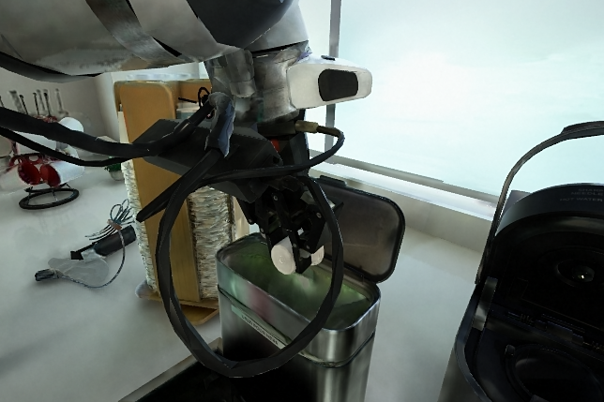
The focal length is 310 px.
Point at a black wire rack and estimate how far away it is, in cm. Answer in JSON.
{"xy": [45, 190], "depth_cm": 120.2}
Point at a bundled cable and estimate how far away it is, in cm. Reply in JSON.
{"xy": [85, 268], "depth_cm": 79.7}
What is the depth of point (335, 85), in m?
0.24
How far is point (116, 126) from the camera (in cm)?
170.7
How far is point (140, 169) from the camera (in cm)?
55.3
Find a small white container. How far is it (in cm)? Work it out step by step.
Location: (285, 259)
Edges: (280, 241), (285, 274)
Size in pixels = sqrt((285 - 280)^2 + (274 - 241)^2) = 33 px
Real size: about 3.8 cm
Distance = focal length * real size / size in pixels = 310 * 3.8 / 33 = 35.7 cm
